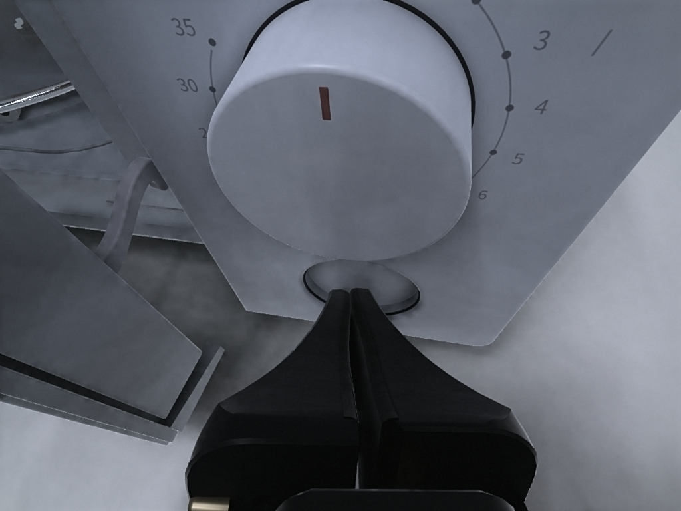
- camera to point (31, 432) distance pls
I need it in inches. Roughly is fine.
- About 6 inches.
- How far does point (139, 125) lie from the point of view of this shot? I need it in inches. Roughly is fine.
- About 3 inches.
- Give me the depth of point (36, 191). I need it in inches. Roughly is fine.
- About 6 inches.
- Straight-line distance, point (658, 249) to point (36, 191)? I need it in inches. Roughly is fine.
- About 11 inches.
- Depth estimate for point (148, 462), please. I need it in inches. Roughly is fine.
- About 5 inches.
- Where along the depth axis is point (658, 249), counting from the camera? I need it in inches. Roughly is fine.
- About 7 inches.
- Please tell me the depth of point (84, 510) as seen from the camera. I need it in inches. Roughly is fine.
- About 5 inches.
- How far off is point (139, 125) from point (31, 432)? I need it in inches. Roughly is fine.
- About 6 inches.
